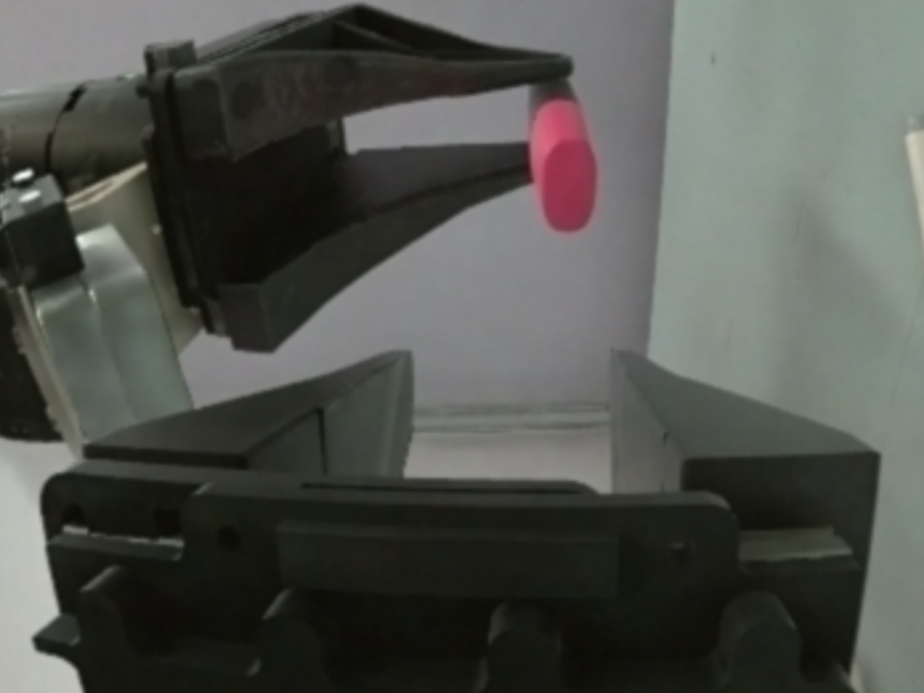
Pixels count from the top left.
If the end effector should aim straight at the pink highlighter cap at <577, 171>, what in-plane move is needed? In m, please. Reply in plain English.
Answer:
To line the gripper up with the pink highlighter cap at <577, 171>, it should move 0.014 metres right and 0.054 metres up.
In 3D, how far are the fingertips from the spot at <914, 513>? In m, please. Reply in plain English.
Answer:
From the fingertips, the distance to the spot at <914, 513> comes to 0.161 metres.
Please tell me the depth of the pink highlighter cap at <577, 171> as seen from the camera. In m, please. Reply in plain English.
Answer:
The distance between the lens and the pink highlighter cap at <577, 171> is 0.179 metres.
